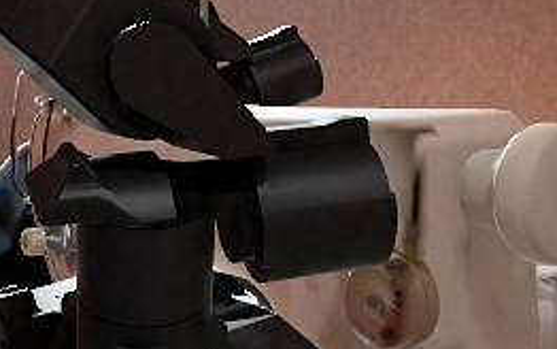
nearer of the sewing machine stitch dial at (394, 318) and point (71, 233): The sewing machine stitch dial at (394, 318).
d_depth(point (290, 77), point (292, 122)): 0.362 m.
the cream sewing machine handwheel at (547, 175) compared to point (188, 84), nearer: Point (188, 84).
